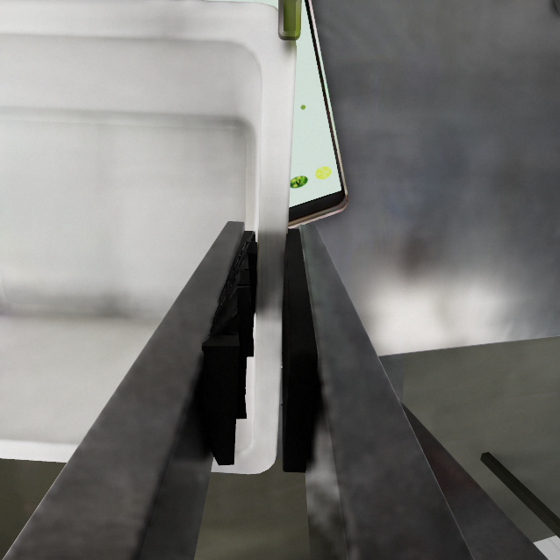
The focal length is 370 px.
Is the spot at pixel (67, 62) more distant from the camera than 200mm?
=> no
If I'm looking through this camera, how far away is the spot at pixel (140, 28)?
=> 68mm
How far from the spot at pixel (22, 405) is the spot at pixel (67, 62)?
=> 94mm
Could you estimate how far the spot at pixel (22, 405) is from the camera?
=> 110mm
